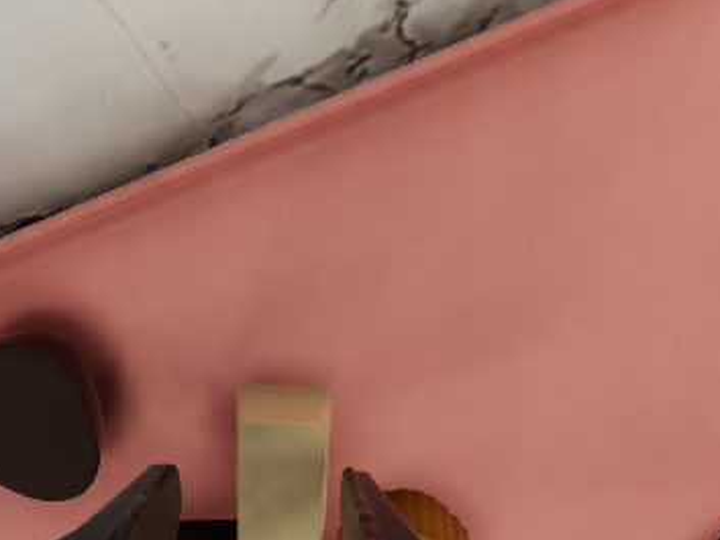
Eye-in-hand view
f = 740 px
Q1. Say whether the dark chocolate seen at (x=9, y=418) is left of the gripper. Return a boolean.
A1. True

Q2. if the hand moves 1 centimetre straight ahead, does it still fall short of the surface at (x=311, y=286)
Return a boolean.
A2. True

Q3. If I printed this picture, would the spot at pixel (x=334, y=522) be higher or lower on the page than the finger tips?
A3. Lower.

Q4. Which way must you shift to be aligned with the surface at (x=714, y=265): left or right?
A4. Right.

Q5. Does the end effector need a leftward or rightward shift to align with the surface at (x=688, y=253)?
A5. Right.

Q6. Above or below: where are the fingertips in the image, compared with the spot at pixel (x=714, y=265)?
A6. Below.

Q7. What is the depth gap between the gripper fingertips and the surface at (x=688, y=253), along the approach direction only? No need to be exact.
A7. Roughly 0.04 metres.

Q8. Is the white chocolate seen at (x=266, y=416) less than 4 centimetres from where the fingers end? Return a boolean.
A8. True

